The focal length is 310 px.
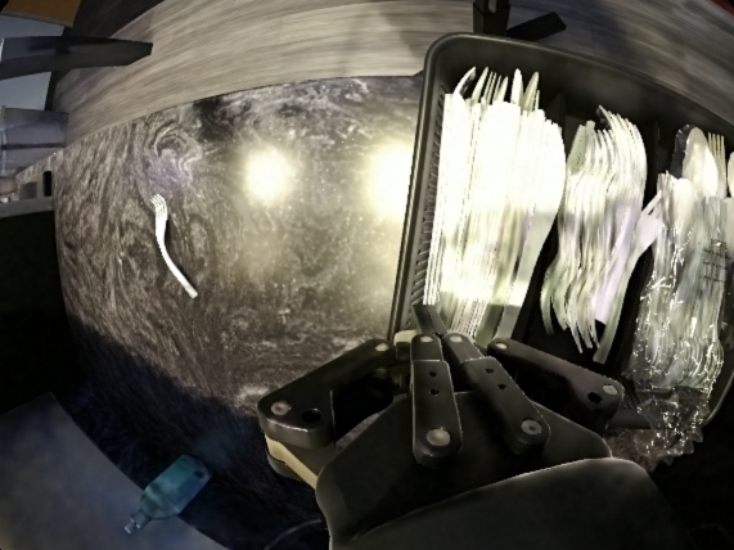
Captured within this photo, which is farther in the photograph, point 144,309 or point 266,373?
point 144,309

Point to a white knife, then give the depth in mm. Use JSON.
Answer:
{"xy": [557, 183], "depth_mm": 167}

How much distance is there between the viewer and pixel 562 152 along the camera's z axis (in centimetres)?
16.0

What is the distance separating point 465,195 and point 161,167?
1.182ft

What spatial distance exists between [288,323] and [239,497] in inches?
15.50

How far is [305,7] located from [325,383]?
1.447 metres

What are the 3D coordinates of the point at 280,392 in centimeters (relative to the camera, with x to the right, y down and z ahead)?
(-2.6, 3.6, 8.8)

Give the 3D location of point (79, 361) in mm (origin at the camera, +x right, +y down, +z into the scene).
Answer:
(-763, 225, 561)

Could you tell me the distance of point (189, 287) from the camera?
1.100 feet

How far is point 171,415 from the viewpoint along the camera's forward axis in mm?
432

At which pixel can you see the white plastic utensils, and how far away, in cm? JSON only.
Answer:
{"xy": [684, 329], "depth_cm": 13.3}

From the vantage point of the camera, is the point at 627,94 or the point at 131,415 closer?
the point at 627,94

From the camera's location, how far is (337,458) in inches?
2.70

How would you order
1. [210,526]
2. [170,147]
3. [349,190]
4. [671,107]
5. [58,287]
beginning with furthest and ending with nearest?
[58,287] → [210,526] → [170,147] → [349,190] → [671,107]

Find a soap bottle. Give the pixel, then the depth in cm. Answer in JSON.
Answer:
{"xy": [171, 490], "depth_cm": 34.9}

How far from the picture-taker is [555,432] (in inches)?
2.76

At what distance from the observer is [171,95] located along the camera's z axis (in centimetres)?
122.4

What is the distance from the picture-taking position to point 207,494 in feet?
1.363

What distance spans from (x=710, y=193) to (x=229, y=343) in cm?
47.8

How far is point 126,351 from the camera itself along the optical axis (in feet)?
1.435
